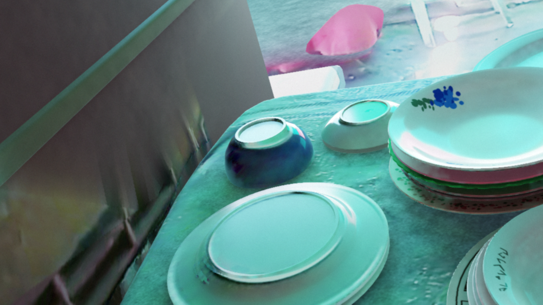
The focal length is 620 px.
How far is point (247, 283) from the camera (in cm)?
60.4
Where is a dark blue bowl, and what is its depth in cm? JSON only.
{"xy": [257, 160], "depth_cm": 81.4}
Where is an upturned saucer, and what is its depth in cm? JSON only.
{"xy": [371, 132], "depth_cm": 84.5}
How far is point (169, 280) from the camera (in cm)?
66.4
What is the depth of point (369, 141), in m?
0.839
